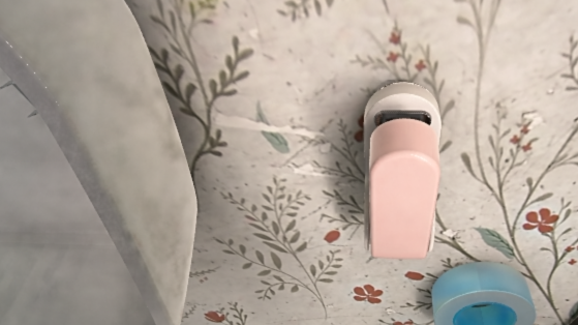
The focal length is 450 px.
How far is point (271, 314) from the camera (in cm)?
25.9
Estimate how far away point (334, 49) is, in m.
0.15
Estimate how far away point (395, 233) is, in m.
0.15
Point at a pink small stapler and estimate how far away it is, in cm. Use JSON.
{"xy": [412, 200], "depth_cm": 14.1}
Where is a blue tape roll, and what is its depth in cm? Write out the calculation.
Position in the image: (482, 289)
Opposite edges: (433, 308), (532, 299)
Apparent size = √((532 − 433)² + (308 − 299)²) = 99 px
Actual size ≈ 4.6 cm
Distance from the camera = focal length × actual size / apparent size = 450 × 4.6 / 99 = 20.9 cm
